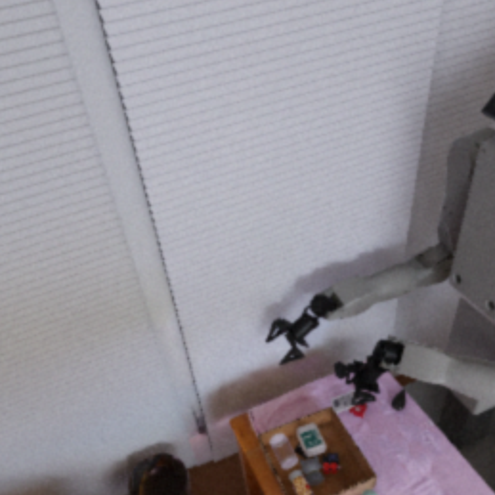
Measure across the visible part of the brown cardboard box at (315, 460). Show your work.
Physical size ~ 25.7 cm
Edges: (275, 481), (355, 441)
Size in the image = sqrt((355 - 275)**2 + (481 - 441)**2) = 89 px
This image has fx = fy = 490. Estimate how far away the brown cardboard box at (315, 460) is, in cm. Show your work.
Distance from the camera = focal length * physical size / size in the image = 490 * 25.7 / 89 = 141.5 cm
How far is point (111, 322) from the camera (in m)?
1.427
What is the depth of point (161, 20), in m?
0.996
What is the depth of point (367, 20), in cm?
117.5
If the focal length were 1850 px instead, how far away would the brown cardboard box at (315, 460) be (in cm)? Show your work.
Distance from the camera = focal length * physical size / size in the image = 1850 * 25.7 / 89 = 534.2 cm
